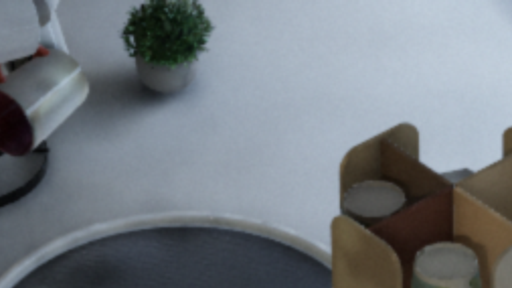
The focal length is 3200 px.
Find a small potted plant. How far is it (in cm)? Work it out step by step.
Position in the image: (158, 61)
Endpoints: (123, 27), (200, 53)
Size in the image = √((200 − 123)² + (53 − 27)²) = 81 px
Physical size ≈ 9.8 cm
Distance = focal length × physical size / size in the image = 3200 × 9.8 / 81 = 387.2 cm
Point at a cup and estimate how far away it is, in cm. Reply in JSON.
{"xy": [444, 280], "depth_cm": 289.9}
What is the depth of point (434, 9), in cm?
405.4
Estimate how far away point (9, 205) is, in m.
3.75
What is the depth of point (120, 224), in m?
3.66
